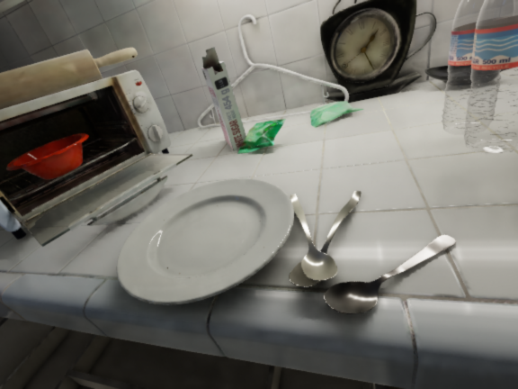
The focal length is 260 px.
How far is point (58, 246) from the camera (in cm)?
41.9
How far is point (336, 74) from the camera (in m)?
0.598
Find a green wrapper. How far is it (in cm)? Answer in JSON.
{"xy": [325, 115], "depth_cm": 55.6}
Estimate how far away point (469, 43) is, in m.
0.311
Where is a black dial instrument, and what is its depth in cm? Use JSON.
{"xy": [362, 40], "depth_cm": 54.3}
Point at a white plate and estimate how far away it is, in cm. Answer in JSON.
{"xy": [259, 213], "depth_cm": 32.4}
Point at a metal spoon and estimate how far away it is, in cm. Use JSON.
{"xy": [368, 293], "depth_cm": 20.8}
